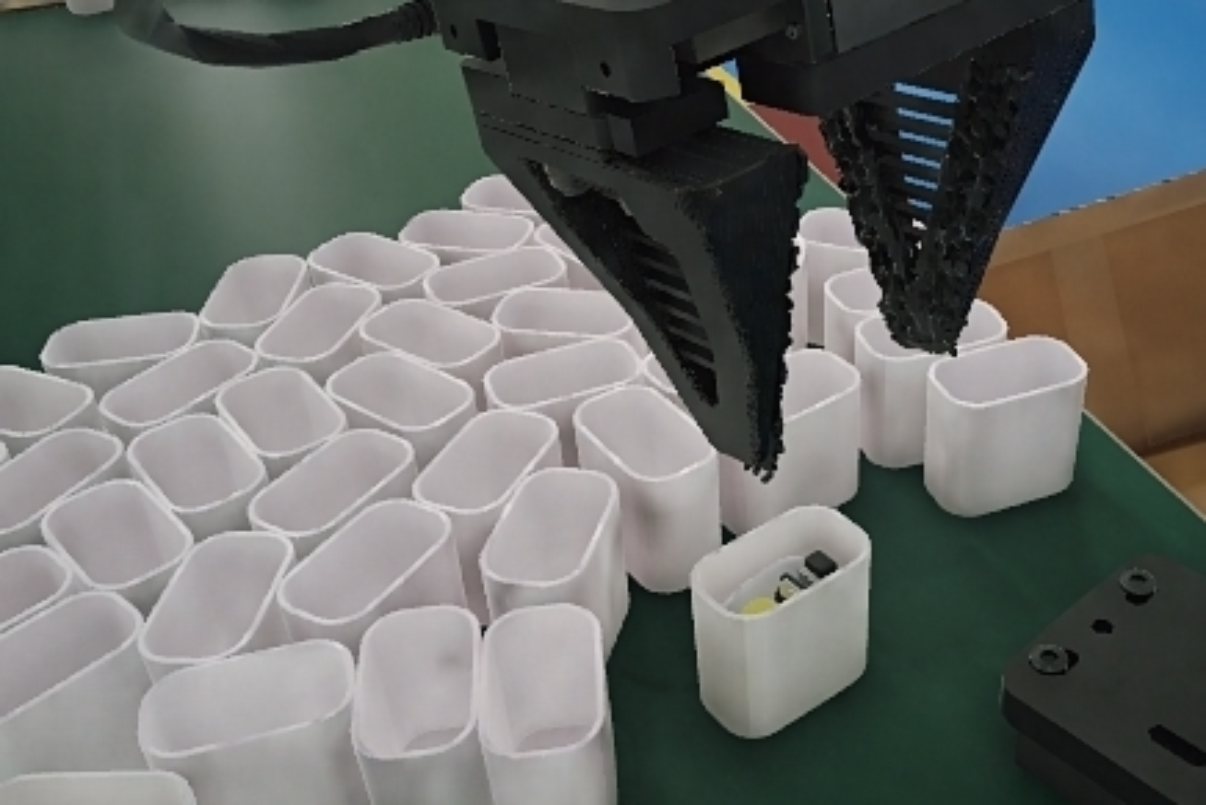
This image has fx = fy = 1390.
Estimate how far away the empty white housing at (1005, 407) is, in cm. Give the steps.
True span ≈ 5.1 cm
Endpoints: (1005, 343), (1005, 509)
Span in the image = 509 - 343 = 166 px
Depth = focal length · true span / span in the image = 1390 · 5.1 / 166 = 42.7 cm
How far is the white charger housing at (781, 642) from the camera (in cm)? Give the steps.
True span ≈ 5.5 cm
Endpoints: (781, 515), (781, 726)
Span in the image = 726 - 515 = 211 px
Depth = focal length · true span / span in the image = 1390 · 5.5 / 211 = 36.2 cm
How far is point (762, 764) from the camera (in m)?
0.35
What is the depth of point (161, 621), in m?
0.34
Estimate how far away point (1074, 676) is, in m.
0.34
